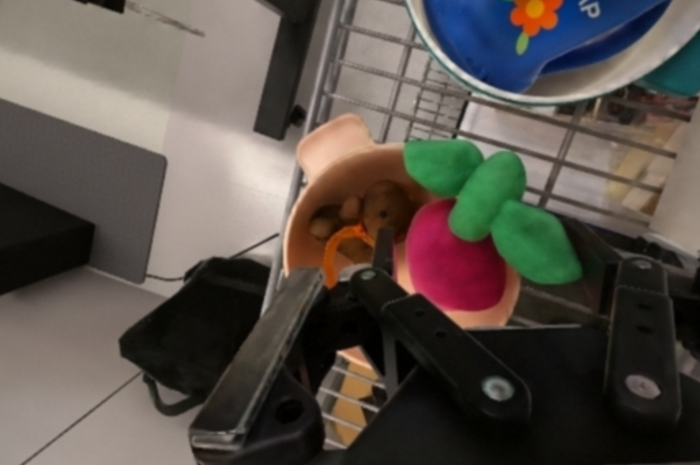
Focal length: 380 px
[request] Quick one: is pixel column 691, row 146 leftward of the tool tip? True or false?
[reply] False
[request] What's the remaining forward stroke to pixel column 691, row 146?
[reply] 4.4 cm
